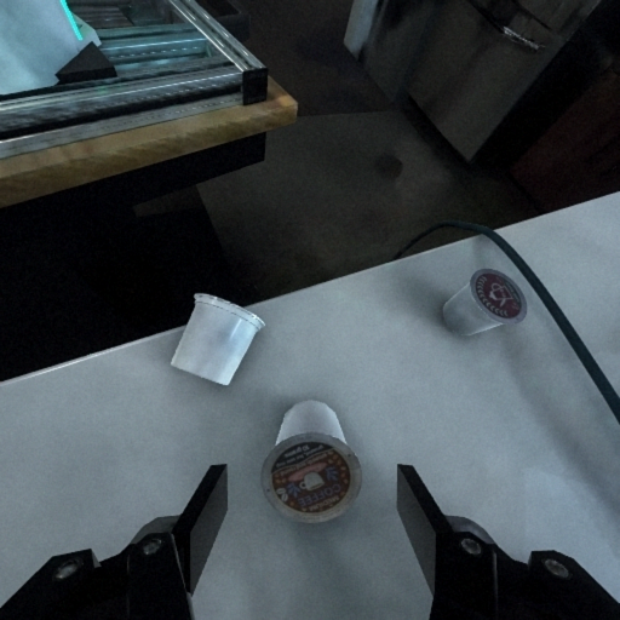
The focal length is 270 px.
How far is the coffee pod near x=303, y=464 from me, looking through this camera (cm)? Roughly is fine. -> 13
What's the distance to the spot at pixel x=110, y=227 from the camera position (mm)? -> 405
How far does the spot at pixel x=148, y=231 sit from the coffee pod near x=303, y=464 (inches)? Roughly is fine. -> 53
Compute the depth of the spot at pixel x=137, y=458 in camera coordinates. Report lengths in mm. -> 162
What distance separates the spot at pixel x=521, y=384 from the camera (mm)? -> 239
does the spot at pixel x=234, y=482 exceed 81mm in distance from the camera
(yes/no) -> Yes
